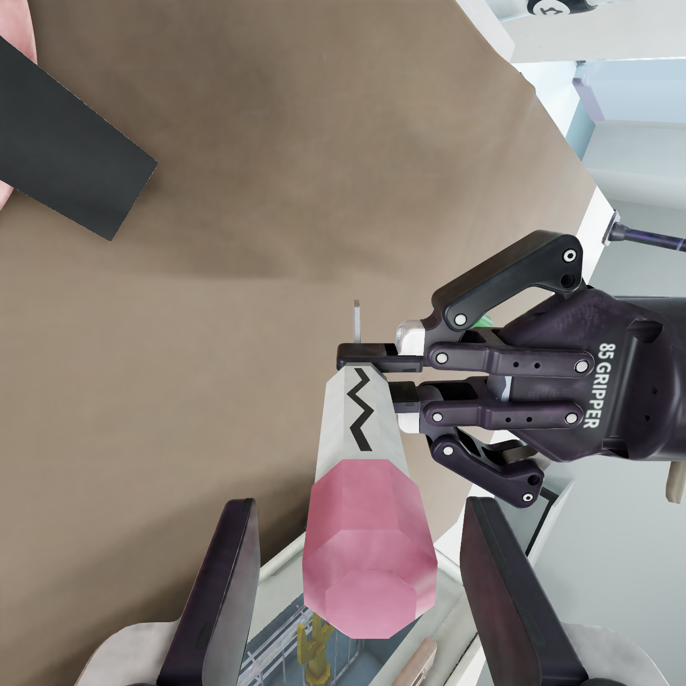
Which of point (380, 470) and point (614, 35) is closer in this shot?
point (380, 470)

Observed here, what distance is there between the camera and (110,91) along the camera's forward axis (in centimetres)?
19.1

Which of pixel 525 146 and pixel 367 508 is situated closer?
pixel 367 508

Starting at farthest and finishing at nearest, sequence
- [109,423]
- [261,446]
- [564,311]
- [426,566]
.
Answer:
[261,446] → [109,423] → [564,311] → [426,566]

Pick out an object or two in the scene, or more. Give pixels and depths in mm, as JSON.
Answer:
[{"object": "pommel", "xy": [358, 539], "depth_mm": 82}]

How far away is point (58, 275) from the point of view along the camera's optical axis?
7.98 inches

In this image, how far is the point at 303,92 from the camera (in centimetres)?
26.4

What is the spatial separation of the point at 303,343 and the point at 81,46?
230mm

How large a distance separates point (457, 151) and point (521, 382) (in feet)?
0.992

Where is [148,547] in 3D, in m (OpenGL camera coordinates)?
(-0.145, -0.153, -0.310)

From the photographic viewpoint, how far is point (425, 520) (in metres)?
0.096

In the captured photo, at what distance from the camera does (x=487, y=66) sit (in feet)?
1.262

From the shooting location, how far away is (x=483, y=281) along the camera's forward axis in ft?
0.548

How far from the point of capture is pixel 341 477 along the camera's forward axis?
100mm

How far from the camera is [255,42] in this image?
0.230 m

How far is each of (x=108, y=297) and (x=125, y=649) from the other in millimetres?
199

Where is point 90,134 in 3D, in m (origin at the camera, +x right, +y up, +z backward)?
(-0.094, 0.078, -0.154)

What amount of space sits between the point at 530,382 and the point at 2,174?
215 mm
